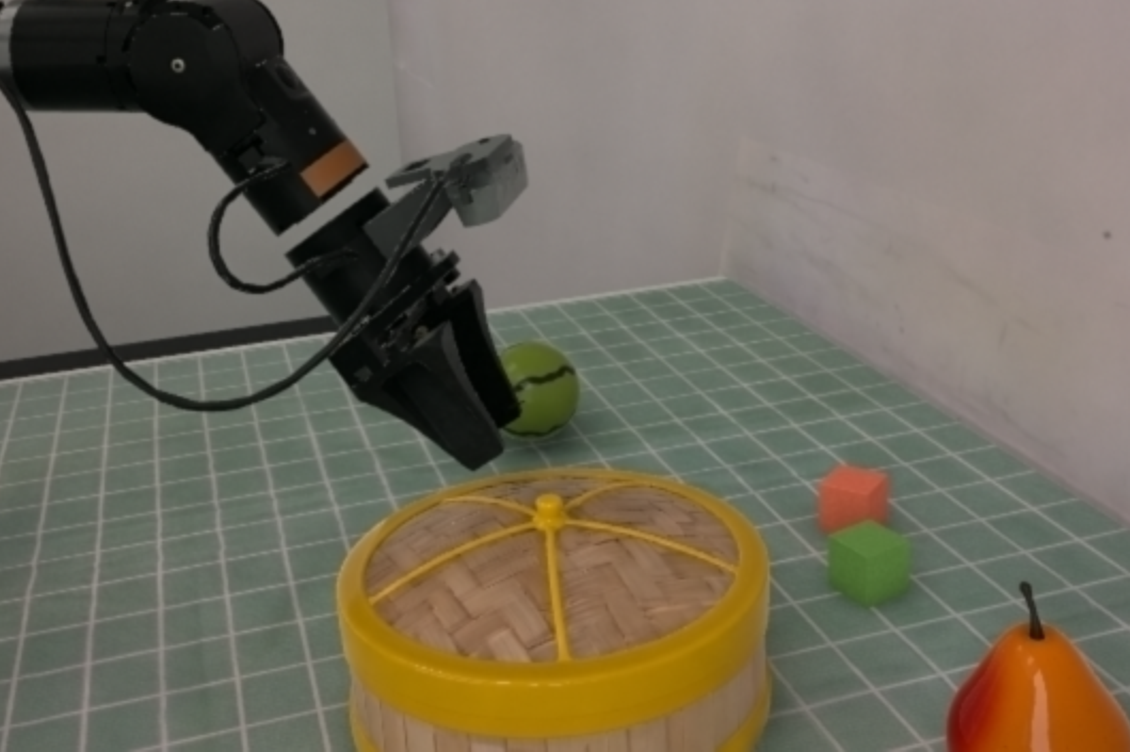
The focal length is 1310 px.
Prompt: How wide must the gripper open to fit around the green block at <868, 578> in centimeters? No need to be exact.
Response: 5

